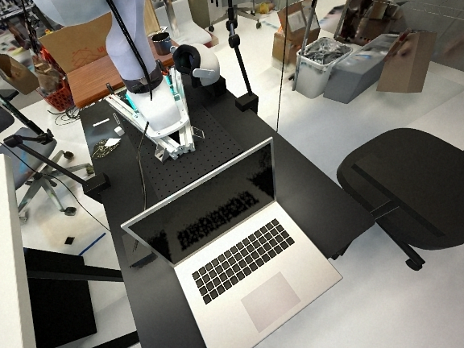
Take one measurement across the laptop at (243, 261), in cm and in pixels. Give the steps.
Physical size: about 33.6 cm
Edges: (195, 180), (281, 326)
Apparent size = sqrt((281 - 195)^2 + (326 - 180)^2) = 169 px
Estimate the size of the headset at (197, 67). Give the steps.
Physical size: about 14.2 cm
Edges: (190, 45), (203, 86)
Apparent size = sqrt((203 - 190)^2 + (86 - 45)^2) = 43 px
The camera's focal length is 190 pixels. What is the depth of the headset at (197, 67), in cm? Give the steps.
Distance = focal length * physical size / apparent size = 190 * 14.2 / 43 = 62.7 cm
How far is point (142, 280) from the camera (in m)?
0.46
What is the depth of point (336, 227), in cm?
45.3
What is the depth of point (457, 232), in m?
0.64
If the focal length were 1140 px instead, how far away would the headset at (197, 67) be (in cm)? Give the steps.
Distance = focal length * physical size / apparent size = 1140 * 14.2 / 43 = 376.5 cm
